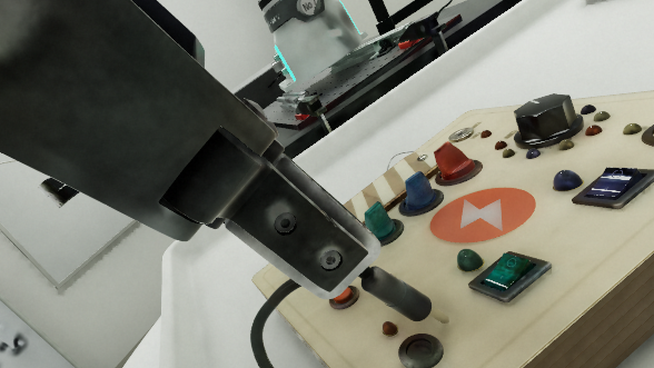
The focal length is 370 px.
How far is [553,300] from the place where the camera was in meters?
0.14

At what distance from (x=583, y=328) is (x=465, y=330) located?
1.18 inches

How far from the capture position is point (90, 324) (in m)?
1.41

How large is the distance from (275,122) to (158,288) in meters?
1.42

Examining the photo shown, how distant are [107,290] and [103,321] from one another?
0.481 feet

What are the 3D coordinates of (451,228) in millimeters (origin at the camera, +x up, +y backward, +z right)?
(-23, -190, 52)

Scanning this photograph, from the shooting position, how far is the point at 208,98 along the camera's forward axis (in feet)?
0.17

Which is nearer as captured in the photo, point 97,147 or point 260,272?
point 97,147

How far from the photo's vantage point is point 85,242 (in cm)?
146.3

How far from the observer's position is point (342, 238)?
0.283 ft

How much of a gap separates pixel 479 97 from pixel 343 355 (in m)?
0.32

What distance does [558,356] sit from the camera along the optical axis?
0.412ft

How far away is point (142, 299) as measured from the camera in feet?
5.39

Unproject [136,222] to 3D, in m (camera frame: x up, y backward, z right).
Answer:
(-0.200, -1.704, -1.000)

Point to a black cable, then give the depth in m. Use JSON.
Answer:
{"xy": [263, 311], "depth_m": 0.119}

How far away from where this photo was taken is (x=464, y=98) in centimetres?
42.4

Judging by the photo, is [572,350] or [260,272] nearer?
[572,350]

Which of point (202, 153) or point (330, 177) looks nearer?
point (202, 153)
